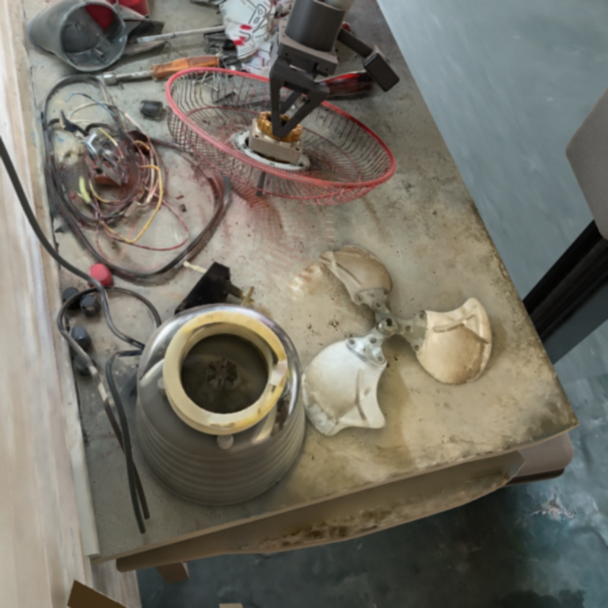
### Tell me the distance between the camera and pixel (343, 533).
A) 70.1 centimetres
B) 98.6 centimetres
A

### How far off is the red wire fan guard @ (267, 167) from the black angular box @ (208, 288)?
A) 15.0 centimetres
B) 27.0 centimetres
C) 48.5 centimetres
A

### The black angular box @ (208, 288) — depth?
A) 73.0 centimetres
B) 122.1 centimetres
A

